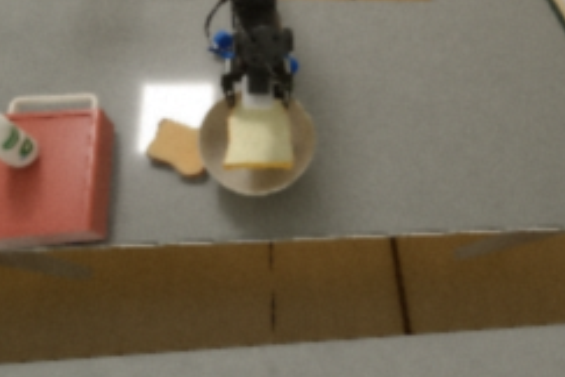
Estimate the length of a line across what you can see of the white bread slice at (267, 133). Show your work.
True size ≈ 10.0 cm
Opposite edges: (227, 133), (290, 133)
Size in pixels = 290 − 227 = 63 px
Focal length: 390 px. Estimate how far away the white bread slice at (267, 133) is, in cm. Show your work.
Depth = focal length × true size ÷ size in pixels = 390 × 10.0 ÷ 63 = 61.9 cm
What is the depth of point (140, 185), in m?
0.692
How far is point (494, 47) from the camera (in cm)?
87.7
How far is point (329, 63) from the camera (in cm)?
82.7
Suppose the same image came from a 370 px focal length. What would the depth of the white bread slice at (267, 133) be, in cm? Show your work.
Depth = focal length × true size ÷ size in pixels = 370 × 10.0 ÷ 63 = 58.7 cm
